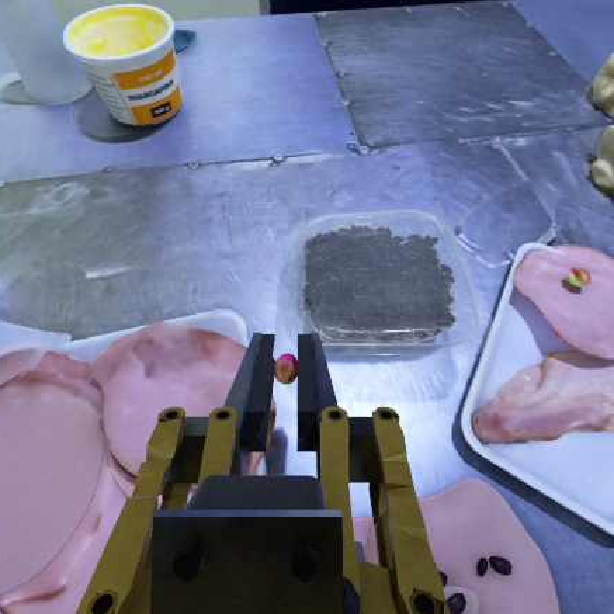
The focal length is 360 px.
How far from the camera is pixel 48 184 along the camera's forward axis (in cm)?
39.3

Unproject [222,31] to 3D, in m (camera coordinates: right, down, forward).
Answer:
(-0.137, -0.446, 0.558)

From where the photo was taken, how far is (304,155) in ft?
1.40

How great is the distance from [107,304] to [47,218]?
0.14m

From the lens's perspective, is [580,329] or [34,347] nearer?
[34,347]

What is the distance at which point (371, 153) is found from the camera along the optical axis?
42.9 cm

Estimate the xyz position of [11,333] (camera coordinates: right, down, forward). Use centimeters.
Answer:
(-22.3, 2.0, 26.7)

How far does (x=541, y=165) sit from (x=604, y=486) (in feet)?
1.13

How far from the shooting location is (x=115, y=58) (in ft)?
1.18

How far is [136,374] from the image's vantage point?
0.26 metres

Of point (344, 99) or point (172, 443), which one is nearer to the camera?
point (172, 443)

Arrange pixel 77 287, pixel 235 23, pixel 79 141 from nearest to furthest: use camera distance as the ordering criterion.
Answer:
pixel 77 287, pixel 79 141, pixel 235 23

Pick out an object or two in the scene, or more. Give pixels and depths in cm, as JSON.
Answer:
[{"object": "upturned white cup", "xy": [66, 80], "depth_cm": 44.5}, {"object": "half olive", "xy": [288, 361], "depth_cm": 20.6}, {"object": "clear plastic container", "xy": [333, 269], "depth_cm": 27.4}, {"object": "white foam tray", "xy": [589, 477], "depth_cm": 26.7}, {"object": "pink bacon slice", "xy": [595, 403], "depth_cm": 28.8}, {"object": "ham slice", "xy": [572, 315], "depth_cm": 30.7}]

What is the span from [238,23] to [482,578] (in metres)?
0.76

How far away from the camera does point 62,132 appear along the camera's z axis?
0.43 meters

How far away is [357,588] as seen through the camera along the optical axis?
0.261 feet

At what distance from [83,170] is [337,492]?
1.497ft

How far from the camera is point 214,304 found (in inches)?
12.93
